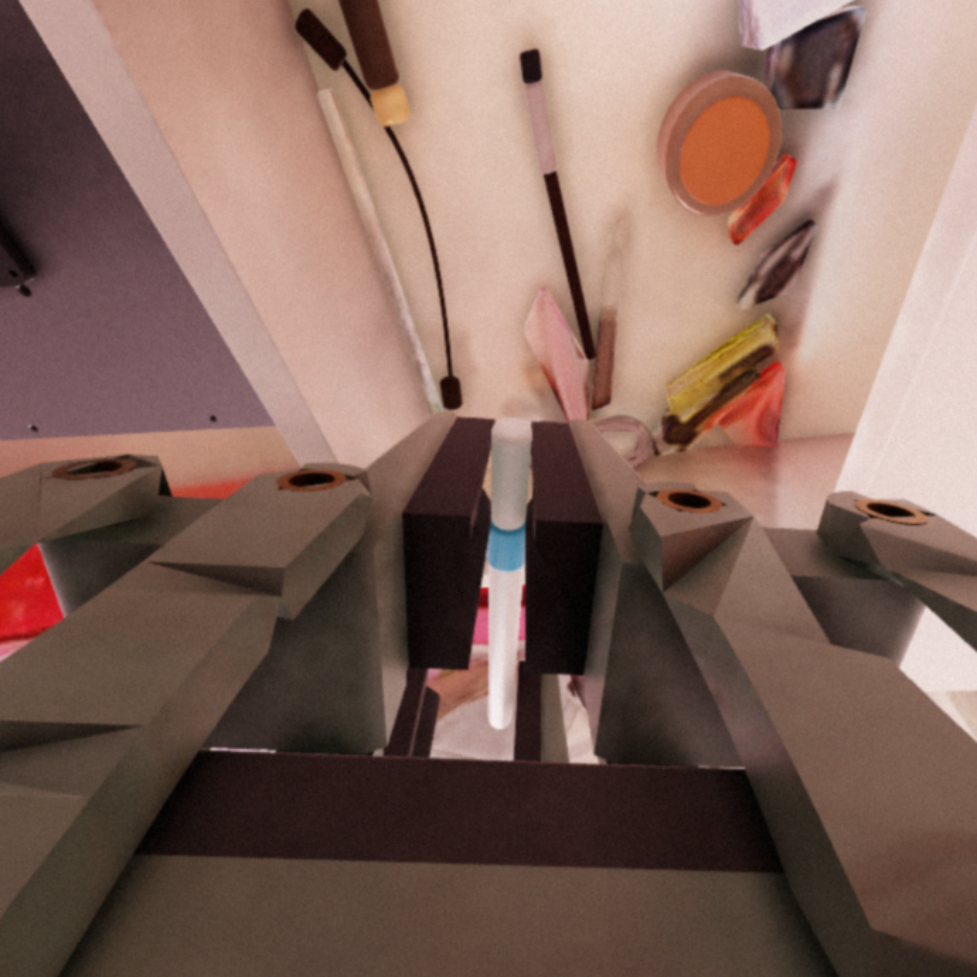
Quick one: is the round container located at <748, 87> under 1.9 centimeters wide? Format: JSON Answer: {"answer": false}
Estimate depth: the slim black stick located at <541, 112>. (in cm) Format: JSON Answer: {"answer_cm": 20.1}
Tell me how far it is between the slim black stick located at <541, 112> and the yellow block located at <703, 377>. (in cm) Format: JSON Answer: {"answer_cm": 14.4}
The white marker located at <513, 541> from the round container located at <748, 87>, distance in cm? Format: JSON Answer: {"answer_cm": 19.0}
